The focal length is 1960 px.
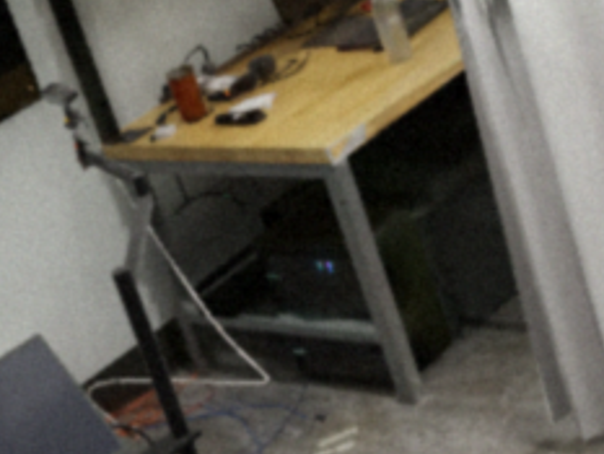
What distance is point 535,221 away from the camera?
464.6 cm

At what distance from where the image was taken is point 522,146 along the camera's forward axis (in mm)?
4604

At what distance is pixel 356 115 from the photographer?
5.219m

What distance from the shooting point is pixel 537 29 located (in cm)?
432.1

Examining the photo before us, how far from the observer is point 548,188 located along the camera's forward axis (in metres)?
4.651

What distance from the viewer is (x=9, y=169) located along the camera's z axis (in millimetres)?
5521

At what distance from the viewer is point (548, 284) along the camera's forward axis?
15.425ft

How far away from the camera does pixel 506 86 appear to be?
4.556 metres

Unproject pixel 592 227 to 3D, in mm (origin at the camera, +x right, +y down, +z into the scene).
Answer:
(669, 0, 4496)

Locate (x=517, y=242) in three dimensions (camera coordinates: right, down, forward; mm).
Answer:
(528, 38, 4797)

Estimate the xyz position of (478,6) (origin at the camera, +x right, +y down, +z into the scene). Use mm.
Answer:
(403, -504, 4471)

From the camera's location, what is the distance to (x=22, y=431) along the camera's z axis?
3012mm
